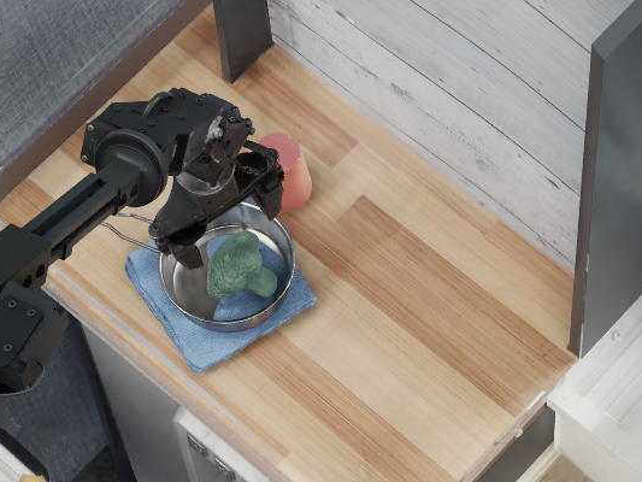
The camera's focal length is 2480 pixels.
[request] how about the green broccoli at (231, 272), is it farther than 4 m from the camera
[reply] Nope
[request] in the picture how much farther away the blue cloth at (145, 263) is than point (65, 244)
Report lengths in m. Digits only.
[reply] 0.36
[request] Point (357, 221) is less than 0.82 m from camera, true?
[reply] Nope
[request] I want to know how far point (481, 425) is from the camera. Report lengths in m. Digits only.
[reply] 1.71
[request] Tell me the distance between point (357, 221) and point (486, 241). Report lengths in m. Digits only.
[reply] 0.09
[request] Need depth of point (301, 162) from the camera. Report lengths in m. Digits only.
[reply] 1.76
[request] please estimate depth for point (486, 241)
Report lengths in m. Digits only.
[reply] 1.78
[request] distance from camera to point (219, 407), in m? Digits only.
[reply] 1.73
